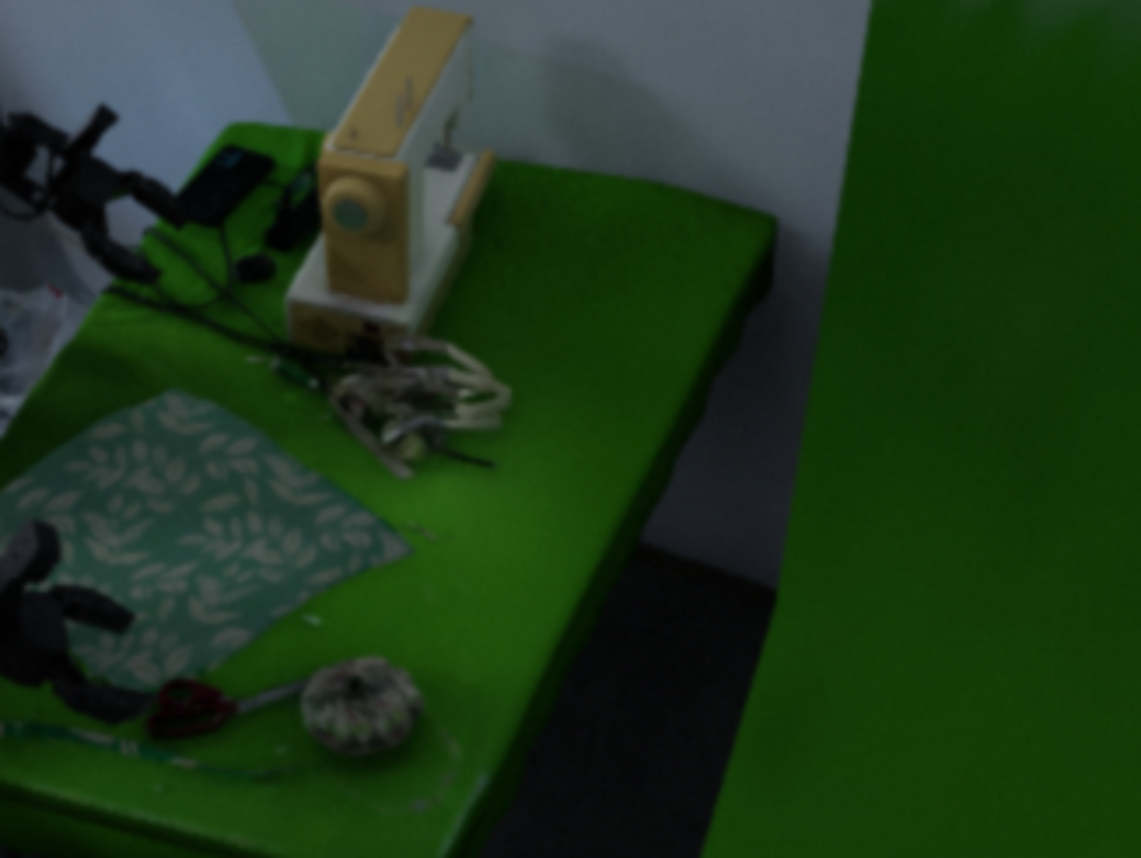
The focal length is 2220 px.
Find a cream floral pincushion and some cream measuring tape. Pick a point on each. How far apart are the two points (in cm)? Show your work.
Cream floral pincushion: at (341, 705), depth: about 233.1 cm
Cream measuring tape: at (393, 379), depth: about 274.8 cm
Difference across the image: about 35.3 cm
Depth difference = 274.8 - 233.1 = 41.7 cm
Straight-line distance = sqrt(difference across the image^2 + depth difference^2) = sqrt(35.3^2 + 41.7^2) = 54.6 cm
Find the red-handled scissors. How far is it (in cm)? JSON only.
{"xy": [183, 712], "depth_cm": 237.6}
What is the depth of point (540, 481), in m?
2.672
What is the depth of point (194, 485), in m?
2.649
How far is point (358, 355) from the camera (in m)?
2.782
